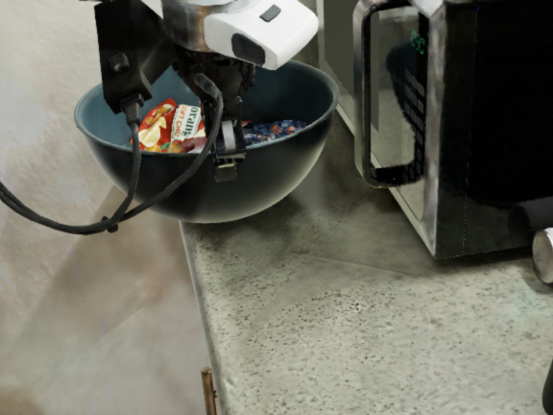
**At what distance from the camera does the spot at pixel (420, 242) appear?
a. 93 centimeters
b. 134 centimeters**
a

**At what distance from the camera does the spot at pixel (13, 236) appear?
a. 732 centimeters
b. 235 centimeters
c. 133 centimeters
d. 414 centimeters**
c

**At what distance from the camera does the spot at pixel (320, 167) appear?
a. 78 centimeters
b. 110 centimeters**
b

**At what distance from the camera does the spot at pixel (3, 107) appear?
a. 234 centimeters
b. 446 centimeters
c. 123 centimeters**
c

**At what distance from the camera does the spot at pixel (215, 160) appear?
a. 169 centimeters
b. 80 centimeters
c. 38 centimeters**
b

